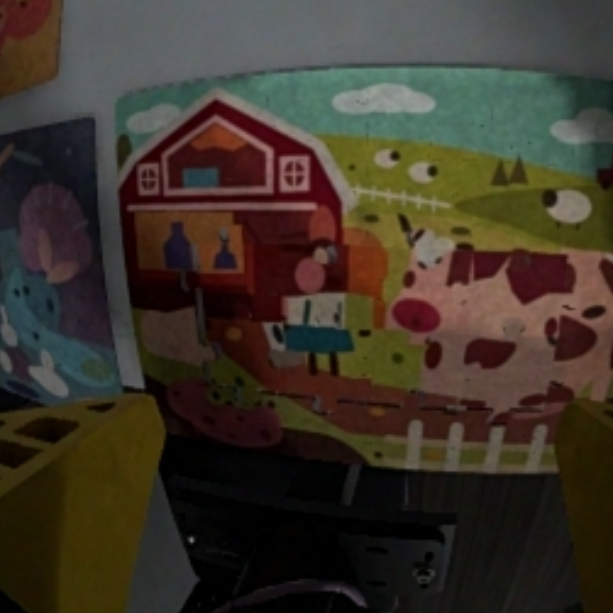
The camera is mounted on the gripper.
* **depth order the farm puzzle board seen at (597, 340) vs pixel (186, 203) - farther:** pixel (186, 203)
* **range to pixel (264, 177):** 22.4 cm
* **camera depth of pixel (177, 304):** 26.4 cm
